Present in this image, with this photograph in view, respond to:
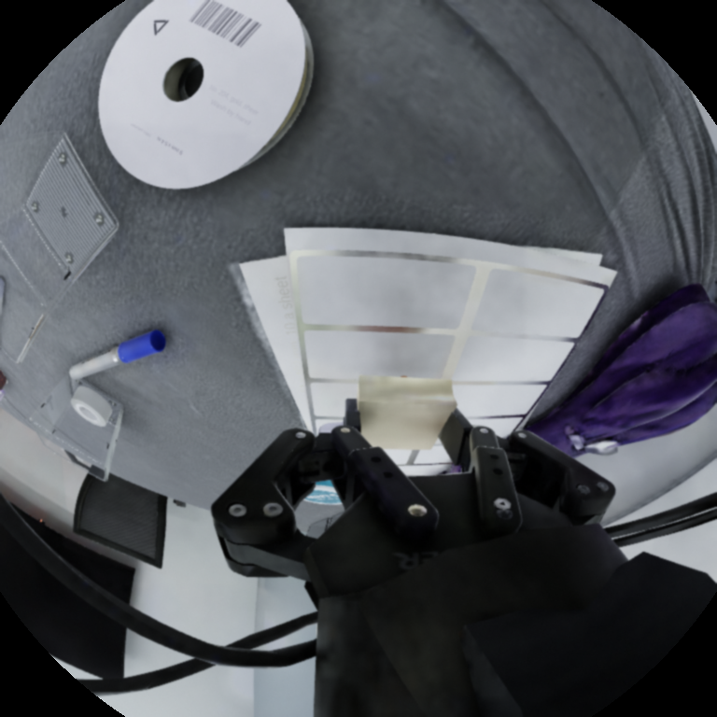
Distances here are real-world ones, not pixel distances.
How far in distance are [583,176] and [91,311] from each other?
1.106 feet

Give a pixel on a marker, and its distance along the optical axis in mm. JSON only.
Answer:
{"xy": [109, 358], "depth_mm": 180}

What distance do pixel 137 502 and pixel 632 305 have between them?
59.96 inches

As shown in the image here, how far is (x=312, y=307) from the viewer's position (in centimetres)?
16.8

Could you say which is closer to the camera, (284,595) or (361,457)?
(361,457)

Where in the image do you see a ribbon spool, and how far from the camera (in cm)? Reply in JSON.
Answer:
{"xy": [161, 140], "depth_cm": 8.0}

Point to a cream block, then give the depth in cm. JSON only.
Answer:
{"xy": [412, 425], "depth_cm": 15.8}

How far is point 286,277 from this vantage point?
153 mm

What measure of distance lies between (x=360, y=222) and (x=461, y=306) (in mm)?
77

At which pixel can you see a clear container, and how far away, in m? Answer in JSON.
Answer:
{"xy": [77, 439], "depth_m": 0.185}

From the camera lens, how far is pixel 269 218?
130mm

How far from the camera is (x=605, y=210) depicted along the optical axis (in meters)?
0.111

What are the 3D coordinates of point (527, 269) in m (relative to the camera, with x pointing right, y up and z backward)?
(0.097, 0.051, -0.145)

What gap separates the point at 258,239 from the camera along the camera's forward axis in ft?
0.454

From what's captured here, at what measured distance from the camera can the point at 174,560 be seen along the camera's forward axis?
1.162 metres

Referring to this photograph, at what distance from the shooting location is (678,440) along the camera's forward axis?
18.9cm

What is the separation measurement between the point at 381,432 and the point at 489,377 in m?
0.105

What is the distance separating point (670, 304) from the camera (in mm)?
127

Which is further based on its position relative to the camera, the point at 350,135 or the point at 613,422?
the point at 613,422

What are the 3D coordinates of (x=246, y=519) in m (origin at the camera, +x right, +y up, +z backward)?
(-0.029, -0.042, -0.065)

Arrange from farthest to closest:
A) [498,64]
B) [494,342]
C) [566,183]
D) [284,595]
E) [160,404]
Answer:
[284,595], [160,404], [494,342], [566,183], [498,64]
